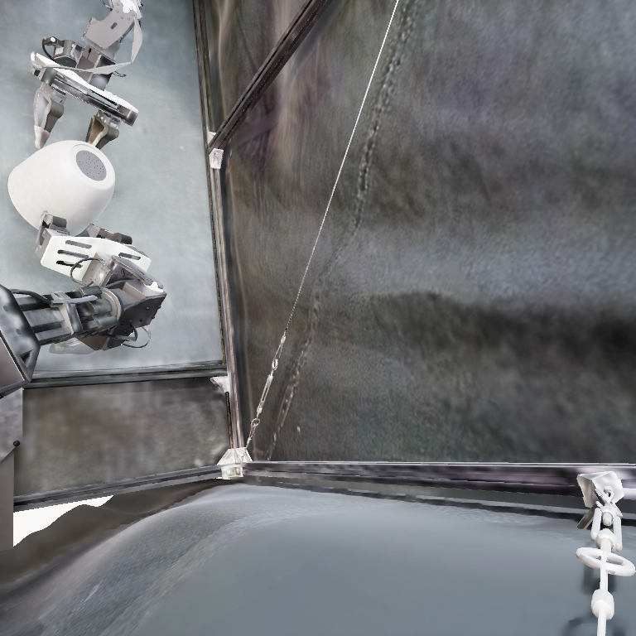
Input: Find the depth of pixel (214, 467). (in inches)
Output: Around 34.6 inches
Input: Say how far pixel (142, 273) is from pixel (214, 467). (in inches)
Output: Around 15.0 inches
Input: At what distance from the camera does the pot @ (82, 175) appear in inches?
Output: Around 28.6 inches
Input: From this vantage point, how far off is pixel (154, 522) in inches?
Output: Around 23.3 inches
Input: Tell me if pixel (265, 118) is nearer to the camera than 84 inches.
Output: Yes
Input: What's the z-distance of pixel (142, 273) from the camera in inches?
Output: Around 26.0 inches
Input: How far back from the lens is pixel (526, 108) in inches?
Output: Around 17.3 inches
Input: Estimate, in the real 3D scene, the distance from pixel (265, 118) to the pot @ (82, 175). (in inches)
Output: Around 14.2 inches
